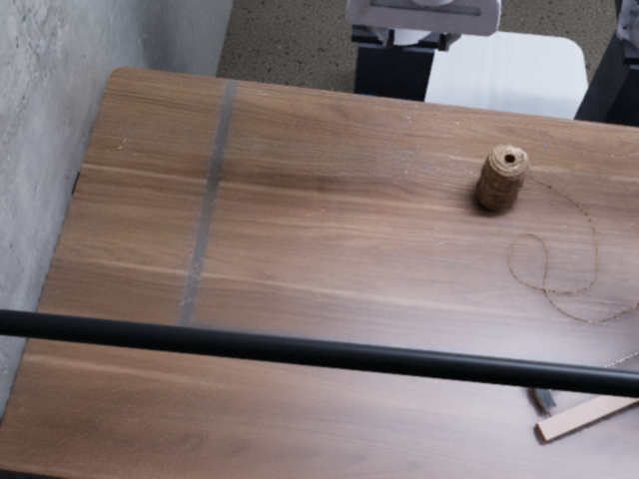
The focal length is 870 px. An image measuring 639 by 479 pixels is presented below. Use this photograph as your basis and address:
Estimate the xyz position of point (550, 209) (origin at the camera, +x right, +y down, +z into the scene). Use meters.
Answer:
(0.383, -0.050, 1.435)

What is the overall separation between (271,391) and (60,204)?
1.495 feet

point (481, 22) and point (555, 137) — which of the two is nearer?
point (481, 22)

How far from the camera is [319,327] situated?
1320mm

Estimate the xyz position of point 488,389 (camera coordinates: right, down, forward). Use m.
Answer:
(0.250, 0.222, 1.280)

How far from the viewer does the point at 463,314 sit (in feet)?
4.388

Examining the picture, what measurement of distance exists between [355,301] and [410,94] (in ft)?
1.770

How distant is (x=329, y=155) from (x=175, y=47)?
0.744 meters

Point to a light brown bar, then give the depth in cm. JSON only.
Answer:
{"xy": [598, 404], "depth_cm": 125.6}

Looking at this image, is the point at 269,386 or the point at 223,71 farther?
the point at 223,71

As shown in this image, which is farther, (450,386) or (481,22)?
(450,386)

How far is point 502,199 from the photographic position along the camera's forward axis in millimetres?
1393

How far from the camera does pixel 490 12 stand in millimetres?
1112

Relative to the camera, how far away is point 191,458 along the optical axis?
3.997 ft

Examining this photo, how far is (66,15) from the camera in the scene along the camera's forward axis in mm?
1302

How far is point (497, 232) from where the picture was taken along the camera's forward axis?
4.629 ft

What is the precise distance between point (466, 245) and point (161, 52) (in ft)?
2.930

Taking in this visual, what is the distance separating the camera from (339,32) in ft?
8.978
